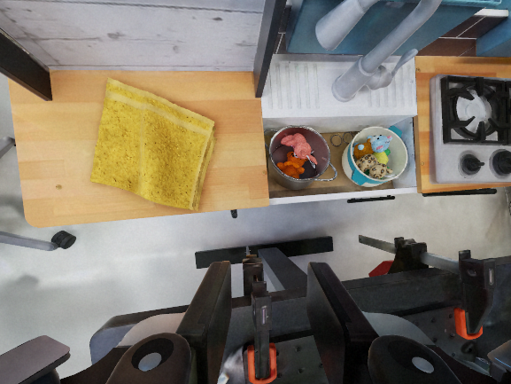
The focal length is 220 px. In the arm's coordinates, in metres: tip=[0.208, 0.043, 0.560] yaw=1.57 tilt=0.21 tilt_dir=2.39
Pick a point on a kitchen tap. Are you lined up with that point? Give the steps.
Kitchen tap: pixel (358, 4)
Where the gripper would land: (234, 217)
Error right in the picture ~ 0.121 m
Error up in the picture ~ 0.243 m
Picture right, in the arm's axes = (cos(yaw), sin(yaw)) = (cos(1.57), sin(1.57)) = (0.001, 1.000)
Picture up, in the arm's axes = (-sin(yaw), cos(yaw)) = (-1.000, 0.001)
Move = error right * picture right + error up * picture up = 0.121 * (0.001, 1.000) + 0.243 * (-1.000, 0.001) = (-0.243, 0.121) m
New position = tip + move = (0.208, 0.043) + (-0.243, 0.121) = (-0.035, 0.164) m
Length of the move = sqrt((-0.243)**2 + 0.121**2) = 0.271 m
Lined up (within 0.02 m)? 0.271 >= 0.02, so no
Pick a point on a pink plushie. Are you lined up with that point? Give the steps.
Pink plushie: pixel (298, 145)
Where the gripper would land: (234, 217)
Error right in the picture ~ 0.126 m
Error up in the picture ~ 0.150 m
Picture right, in the arm's axes = (cos(yaw), sin(yaw)) = (cos(1.57), sin(1.57)) = (0.001, 1.000)
Picture up, in the arm's axes = (-sin(yaw), cos(yaw)) = (-1.000, 0.001)
Move = error right * picture right + error up * picture up = 0.126 * (0.001, 1.000) + 0.150 * (-1.000, 0.001) = (-0.150, 0.126) m
New position = tip + move = (0.208, 0.043) + (-0.150, 0.126) = (0.058, 0.169) m
Length of the move = sqrt((-0.150)**2 + 0.126**2) = 0.196 m
Lined up (within 0.02 m)? 0.196 >= 0.02, so no
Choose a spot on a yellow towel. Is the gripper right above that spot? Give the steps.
Yellow towel: pixel (143, 159)
Where the gripper would land: (234, 217)
Error right in the picture ~ -0.146 m
Error up in the picture ~ 0.102 m
Picture right, in the arm's axes = (cos(yaw), sin(yaw)) = (cos(1.57), sin(1.57)) = (0.001, 1.000)
Picture up, in the arm's axes = (-sin(yaw), cos(yaw)) = (-1.000, 0.001)
Move = error right * picture right + error up * picture up = -0.146 * (0.001, 1.000) + 0.102 * (-1.000, 0.001) = (-0.102, -0.146) m
New position = tip + move = (0.208, 0.043) + (-0.102, -0.146) = (0.106, -0.103) m
Length of the move = sqrt((-0.102)**2 + (-0.146)**2) = 0.178 m
Lined up (within 0.02 m)? 0.178 >= 0.02, so no
